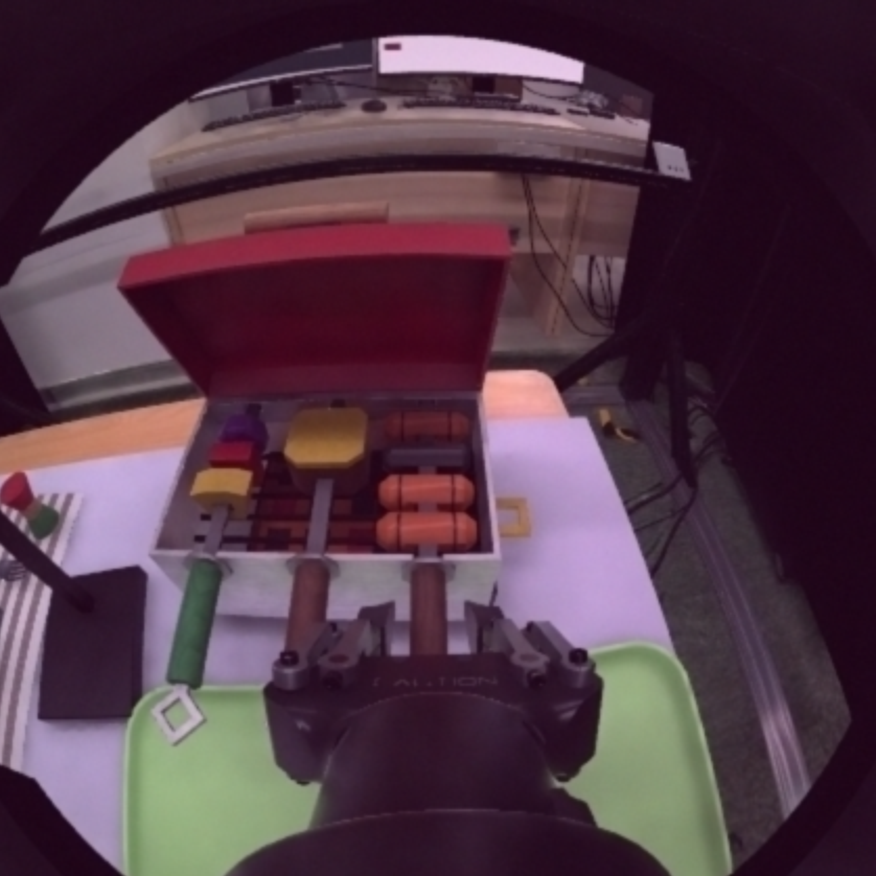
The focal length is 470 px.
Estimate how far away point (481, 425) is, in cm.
29.9
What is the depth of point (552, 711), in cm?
10.5
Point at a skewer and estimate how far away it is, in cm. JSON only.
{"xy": [423, 611], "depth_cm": 22.3}
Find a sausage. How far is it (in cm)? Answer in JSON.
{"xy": [404, 527], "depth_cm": 25.0}
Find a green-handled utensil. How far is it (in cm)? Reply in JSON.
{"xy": [185, 672], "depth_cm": 20.0}
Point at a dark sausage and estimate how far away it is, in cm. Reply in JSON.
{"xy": [429, 454], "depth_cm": 28.2}
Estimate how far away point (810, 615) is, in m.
0.936
